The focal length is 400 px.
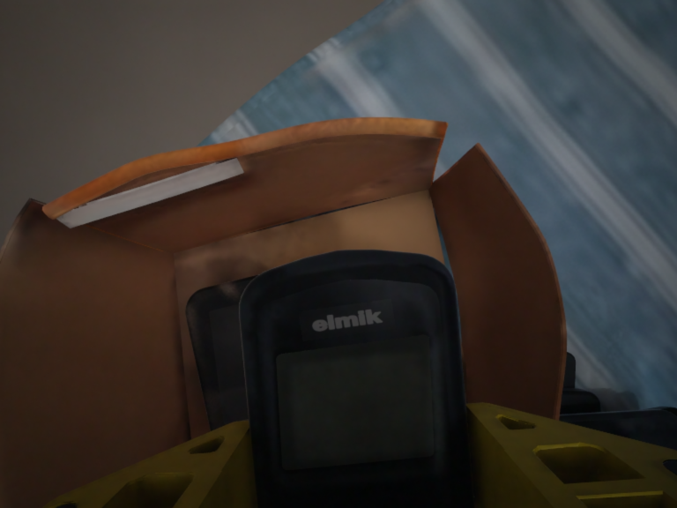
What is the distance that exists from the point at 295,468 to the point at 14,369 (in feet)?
0.45

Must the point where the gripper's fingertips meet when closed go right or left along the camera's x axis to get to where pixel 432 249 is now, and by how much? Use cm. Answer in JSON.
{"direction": "right", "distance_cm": 4.8}

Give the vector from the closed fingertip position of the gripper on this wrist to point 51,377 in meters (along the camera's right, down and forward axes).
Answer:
(-0.121, 0.010, 0.071)

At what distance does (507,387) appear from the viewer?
0.574 ft

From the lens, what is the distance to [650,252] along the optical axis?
23.3 centimetres

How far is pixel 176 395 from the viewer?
207mm

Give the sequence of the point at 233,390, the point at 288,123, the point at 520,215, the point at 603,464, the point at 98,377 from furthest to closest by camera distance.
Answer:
the point at 288,123 → the point at 233,390 → the point at 98,377 → the point at 520,215 → the point at 603,464

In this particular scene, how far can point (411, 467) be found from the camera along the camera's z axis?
7.8 centimetres

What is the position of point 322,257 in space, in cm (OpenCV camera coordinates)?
(-0.3, 0.1, 8.0)

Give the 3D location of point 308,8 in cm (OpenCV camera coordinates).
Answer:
(-5.6, -46.6, 75.1)

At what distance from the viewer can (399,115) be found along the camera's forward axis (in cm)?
23.7

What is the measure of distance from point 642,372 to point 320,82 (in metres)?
0.25

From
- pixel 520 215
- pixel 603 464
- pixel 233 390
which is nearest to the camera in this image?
pixel 603 464

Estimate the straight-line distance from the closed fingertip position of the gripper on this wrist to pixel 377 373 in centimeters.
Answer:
2.0

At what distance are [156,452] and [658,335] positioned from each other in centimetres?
27.9

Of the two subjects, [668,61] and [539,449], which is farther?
[668,61]

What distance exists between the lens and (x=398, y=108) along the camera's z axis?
238 mm

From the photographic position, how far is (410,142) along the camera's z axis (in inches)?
6.26

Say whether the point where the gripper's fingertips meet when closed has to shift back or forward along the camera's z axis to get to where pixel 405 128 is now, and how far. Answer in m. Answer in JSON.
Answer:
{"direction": "forward", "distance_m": 0.055}

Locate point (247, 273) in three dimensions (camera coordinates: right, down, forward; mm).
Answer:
(-50, 11, 219)

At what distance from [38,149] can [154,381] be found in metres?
0.74

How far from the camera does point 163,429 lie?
196 millimetres

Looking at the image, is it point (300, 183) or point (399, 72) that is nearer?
point (300, 183)

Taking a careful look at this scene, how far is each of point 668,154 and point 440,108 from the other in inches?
5.55

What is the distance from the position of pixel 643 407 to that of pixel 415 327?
22.7 cm

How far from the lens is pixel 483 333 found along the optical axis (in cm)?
20.3

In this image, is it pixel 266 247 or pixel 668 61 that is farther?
pixel 668 61
